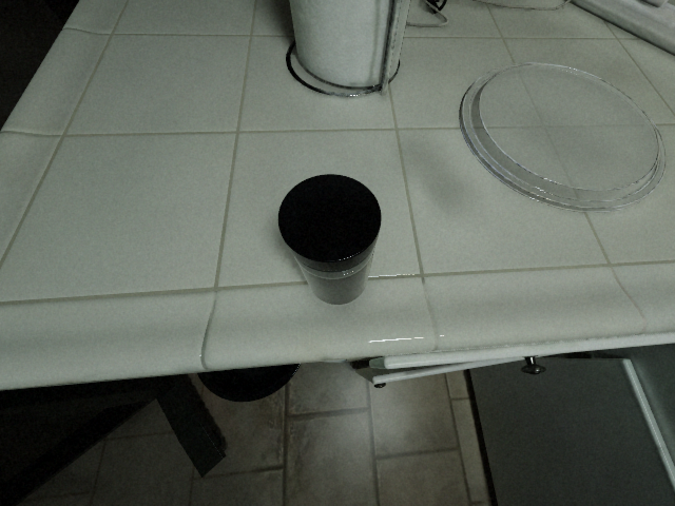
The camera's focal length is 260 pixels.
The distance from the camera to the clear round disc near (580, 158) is 0.22 m.
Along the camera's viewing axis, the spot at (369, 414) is 0.95 m out.
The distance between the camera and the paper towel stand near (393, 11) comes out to 0.21 m.
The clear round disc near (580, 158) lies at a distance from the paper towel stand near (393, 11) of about 0.21 m.
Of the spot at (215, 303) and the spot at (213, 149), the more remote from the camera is the spot at (213, 149).
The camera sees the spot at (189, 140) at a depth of 0.25 m.
